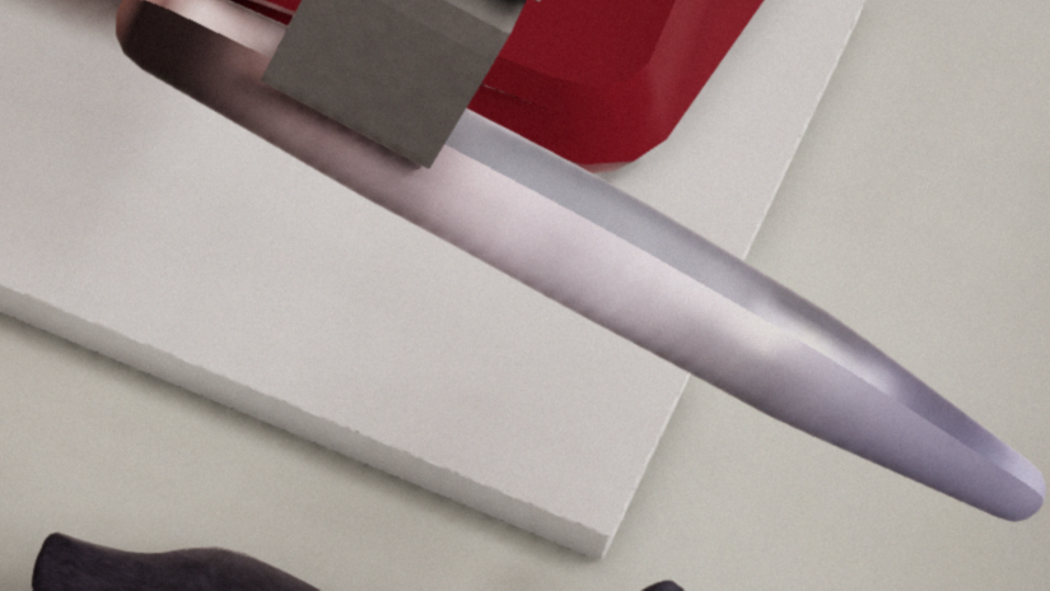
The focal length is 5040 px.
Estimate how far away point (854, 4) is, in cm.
125.2
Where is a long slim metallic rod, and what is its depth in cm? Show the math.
Location: (519, 182)
Edge pixels: (555, 301), (617, 187)
Apparent size = sqrt((617 - 555)^2 + (301 - 187)^2) = 130 px
True size: about 2.4 cm
Distance = focal length * true size / apparent size = 5040 * 2.4 / 130 = 93.0 cm
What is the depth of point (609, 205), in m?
0.913
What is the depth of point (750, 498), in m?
1.117
